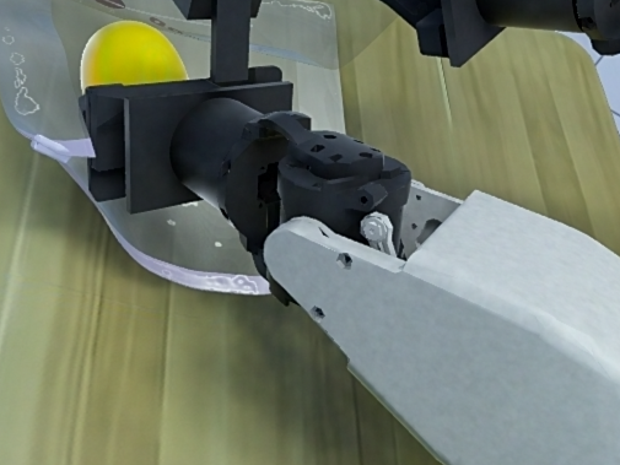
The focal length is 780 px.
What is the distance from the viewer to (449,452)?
32.8 centimetres

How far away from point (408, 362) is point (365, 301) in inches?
1.20

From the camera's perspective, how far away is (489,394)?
12.14 inches

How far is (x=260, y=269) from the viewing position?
407mm

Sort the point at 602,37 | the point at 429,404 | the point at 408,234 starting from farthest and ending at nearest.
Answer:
the point at 408,234 > the point at 602,37 > the point at 429,404

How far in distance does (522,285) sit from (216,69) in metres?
0.208

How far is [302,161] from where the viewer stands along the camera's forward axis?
1.160 ft

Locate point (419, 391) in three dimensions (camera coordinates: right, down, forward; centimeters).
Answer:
(4.5, 6.5, 32.4)

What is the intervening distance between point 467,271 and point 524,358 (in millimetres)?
39

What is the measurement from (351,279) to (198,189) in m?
0.137

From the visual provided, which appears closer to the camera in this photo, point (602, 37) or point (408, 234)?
point (602, 37)

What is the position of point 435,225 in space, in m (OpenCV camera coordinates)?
(0.063, -0.004, 0.392)

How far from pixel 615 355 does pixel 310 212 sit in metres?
0.136

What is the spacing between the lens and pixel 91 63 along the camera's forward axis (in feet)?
1.673

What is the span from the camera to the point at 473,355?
30.5cm

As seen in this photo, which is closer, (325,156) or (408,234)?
(325,156)

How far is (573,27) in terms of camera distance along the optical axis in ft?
1.206

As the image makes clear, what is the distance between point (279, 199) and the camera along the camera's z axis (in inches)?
16.59

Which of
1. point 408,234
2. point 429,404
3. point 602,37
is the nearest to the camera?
point 429,404

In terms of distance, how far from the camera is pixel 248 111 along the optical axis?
42.6 cm

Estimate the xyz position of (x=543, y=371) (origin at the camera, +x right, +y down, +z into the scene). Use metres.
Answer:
(0.088, 0.052, 0.293)
